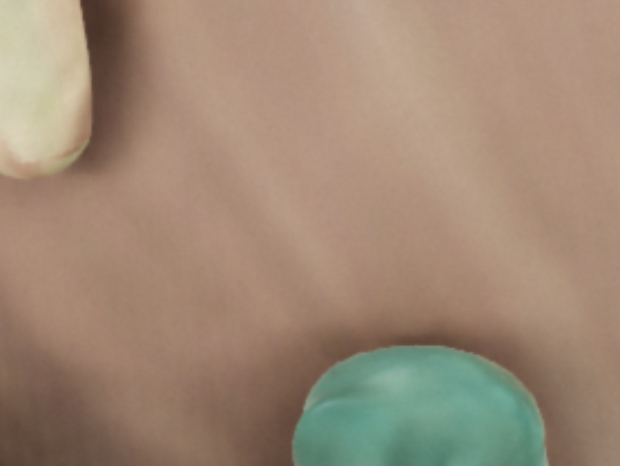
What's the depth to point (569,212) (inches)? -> 9.0 inches
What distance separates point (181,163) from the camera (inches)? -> 9.1 inches
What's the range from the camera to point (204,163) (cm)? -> 23.0 centimeters
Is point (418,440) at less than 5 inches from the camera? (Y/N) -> N
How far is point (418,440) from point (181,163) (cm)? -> 6.3 centimeters
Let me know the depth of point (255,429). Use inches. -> 9.6 inches
